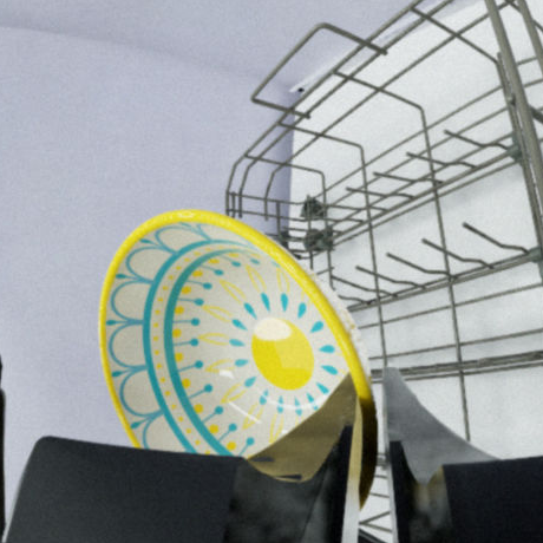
Input: camera-to-spot at pixel (x=290, y=191) minus camera-to-spot at pixel (x=6, y=353)?
(A) 19.8 centimetres
(B) 55.6 centimetres
(C) 11.8 centimetres
(D) 33.1 centimetres
Output: A
Input: Tell me the distance from the viewpoint to the spot at pixel (x=221, y=205).
(A) 139.9 centimetres
(B) 76.1 centimetres
Output: B
Input: Length of the straight line joining the spot at pixel (x=221, y=205) and the spot at pixel (x=209, y=195)?
(A) 2.7 centimetres
(B) 1.7 centimetres
Output: A
Input: Please tell me the depth of the spot at pixel (x=409, y=236) as seen from the camera.
(A) 16.1 centimetres
(B) 53.0 centimetres
(C) 96.3 centimetres
(D) 29.2 centimetres
Output: B
Input: How far into the scene is the spot at pixel (x=191, y=86), counting from the camera?
(A) 73.7 centimetres
(B) 26.5 centimetres
(C) 15.9 centimetres
(D) 44.1 centimetres
Output: A
Input: So how far away from us is the spot at pixel (x=180, y=105) in this picture?
(A) 39.6 centimetres
(B) 245.7 centimetres
(C) 133.7 centimetres
(D) 72.8 centimetres
Output: D
Input: From this vantage point, how far off is the spot at pixel (x=209, y=195)?
(A) 75.1 centimetres
(B) 41.3 centimetres
(C) 248.7 centimetres
(D) 136.7 centimetres
Output: A
